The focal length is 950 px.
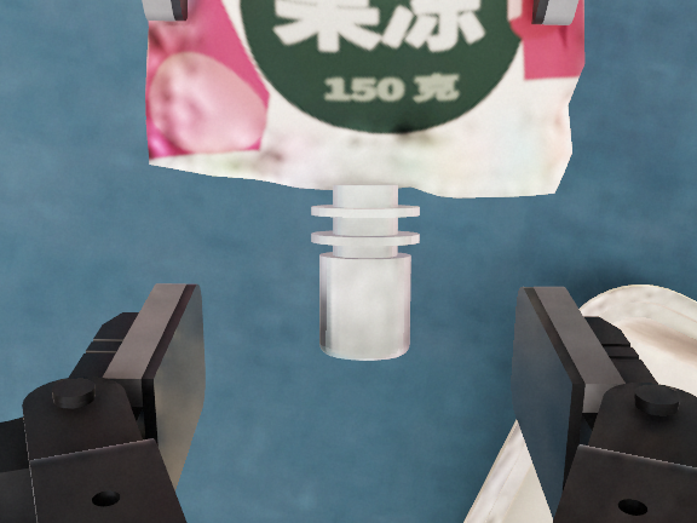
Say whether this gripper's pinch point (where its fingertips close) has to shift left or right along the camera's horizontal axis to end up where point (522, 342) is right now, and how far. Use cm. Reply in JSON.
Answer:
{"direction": "right", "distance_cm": 2.6}

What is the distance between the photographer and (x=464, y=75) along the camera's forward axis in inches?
6.60

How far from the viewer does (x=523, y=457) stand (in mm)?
357

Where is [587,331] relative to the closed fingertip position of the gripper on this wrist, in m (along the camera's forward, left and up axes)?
(-0.020, -0.032, 0.004)

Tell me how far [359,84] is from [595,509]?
100mm

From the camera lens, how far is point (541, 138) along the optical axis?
0.179 m

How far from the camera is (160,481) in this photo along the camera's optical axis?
8.6 cm

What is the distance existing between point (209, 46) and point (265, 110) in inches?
0.60

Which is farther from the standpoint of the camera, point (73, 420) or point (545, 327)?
point (545, 327)

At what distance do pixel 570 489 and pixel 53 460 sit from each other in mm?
48

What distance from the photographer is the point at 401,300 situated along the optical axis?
172mm

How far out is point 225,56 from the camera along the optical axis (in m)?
0.169

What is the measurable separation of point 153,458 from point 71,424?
20 millimetres

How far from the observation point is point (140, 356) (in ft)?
0.410

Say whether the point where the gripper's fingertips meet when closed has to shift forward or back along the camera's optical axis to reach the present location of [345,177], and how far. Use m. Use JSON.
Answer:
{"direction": "forward", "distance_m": 0.023}

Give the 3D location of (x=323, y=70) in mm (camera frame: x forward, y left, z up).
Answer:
(165, 4, 33)

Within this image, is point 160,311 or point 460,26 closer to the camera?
point 160,311

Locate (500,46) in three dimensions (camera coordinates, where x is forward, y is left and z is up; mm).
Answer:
(167, -27, 38)

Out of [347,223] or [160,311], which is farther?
[347,223]

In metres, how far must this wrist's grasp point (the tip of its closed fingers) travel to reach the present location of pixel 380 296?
0.018

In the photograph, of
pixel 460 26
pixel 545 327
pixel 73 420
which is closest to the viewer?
pixel 73 420

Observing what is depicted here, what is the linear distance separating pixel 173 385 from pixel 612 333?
6.5cm

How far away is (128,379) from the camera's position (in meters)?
0.119

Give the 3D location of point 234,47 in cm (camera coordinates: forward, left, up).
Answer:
(16.8, 2.0, 3.8)

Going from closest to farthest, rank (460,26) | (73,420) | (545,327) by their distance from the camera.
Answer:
1. (73,420)
2. (545,327)
3. (460,26)

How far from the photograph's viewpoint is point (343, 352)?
0.563 ft
